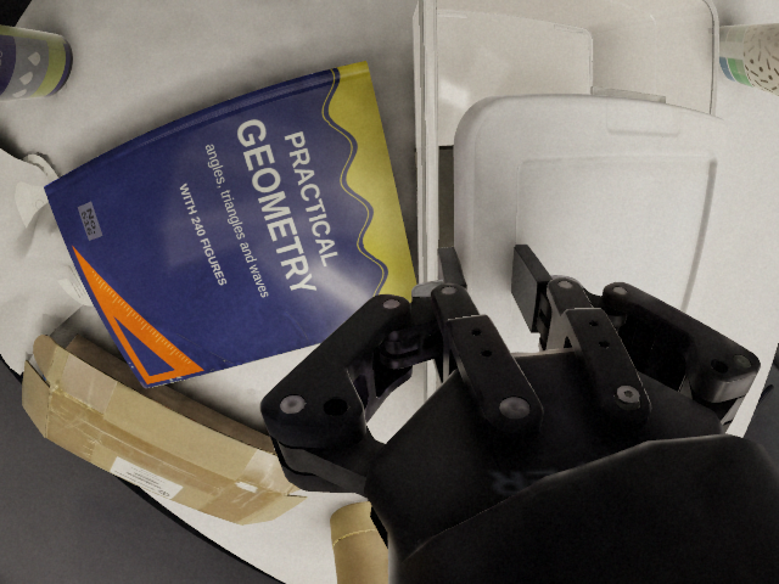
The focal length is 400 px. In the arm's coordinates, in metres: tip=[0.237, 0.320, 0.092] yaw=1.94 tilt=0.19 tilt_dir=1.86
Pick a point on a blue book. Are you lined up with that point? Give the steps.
Blue book: pixel (251, 189)
Going straight down, the gripper lands at: (424, 201)
Gap right in the picture ≈ -0.108 m
Gap up in the picture ≈ 0.025 m
Picture right, in the arm's axes = (cos(yaw), sin(yaw)) = (cos(1.94), sin(1.94)) = (-0.361, 0.933)
Picture up, in the arm's axes = (-sin(yaw), cos(yaw)) = (-0.933, -0.361)
Move = gap right × picture right + gap up × picture up = -0.108 × (-0.361, 0.933) + 0.025 × (-0.933, -0.361) = (0.016, -0.110) m
New position = tip + move = (0.237, 0.320) + (0.016, -0.110) = (0.253, 0.210) m
Distance to move = √(0.016² + (-0.110)²) = 0.111 m
Lined up (within 0.02 m)? 0.111 ≥ 0.02, so no
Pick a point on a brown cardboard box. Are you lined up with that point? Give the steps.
Brown cardboard box: pixel (161, 422)
Going straight down, the gripper lands at: (424, 201)
Gap right in the picture ≈ -0.234 m
Gap up in the picture ≈ -0.147 m
Picture right, in the arm's axes = (cos(yaw), sin(yaw)) = (cos(1.94), sin(1.94)) = (-0.361, 0.933)
Picture up, in the arm's axes = (-sin(yaw), cos(yaw)) = (-0.933, -0.361)
Move = gap right × picture right + gap up × picture up = -0.234 × (-0.361, 0.933) + (-0.147) × (-0.933, -0.361) = (0.222, -0.165) m
New position = tip + move = (0.237, 0.320) + (0.222, -0.165) = (0.459, 0.155) m
Distance to move = √(0.222² + (-0.165)²) = 0.277 m
Lined up (within 0.02 m)? 0.277 ≥ 0.02, so no
